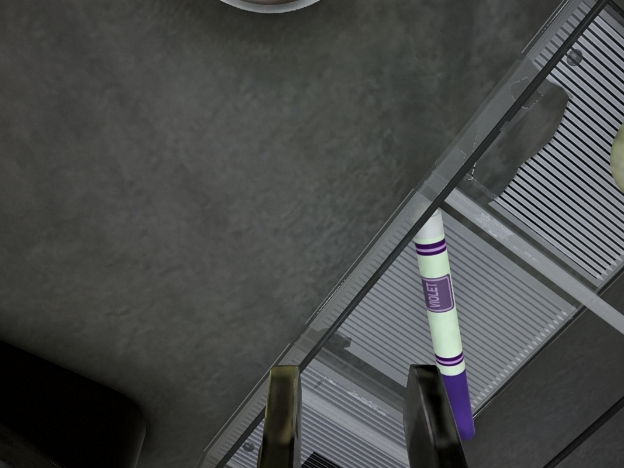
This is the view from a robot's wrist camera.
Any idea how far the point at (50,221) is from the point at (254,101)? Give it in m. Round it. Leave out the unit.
0.13
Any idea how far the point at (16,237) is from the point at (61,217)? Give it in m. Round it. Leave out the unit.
0.03
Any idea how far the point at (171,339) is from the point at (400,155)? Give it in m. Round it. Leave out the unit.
0.16
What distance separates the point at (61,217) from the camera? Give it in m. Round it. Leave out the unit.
0.23
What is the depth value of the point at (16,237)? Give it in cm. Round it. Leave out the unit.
24
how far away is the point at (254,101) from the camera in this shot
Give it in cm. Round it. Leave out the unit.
21
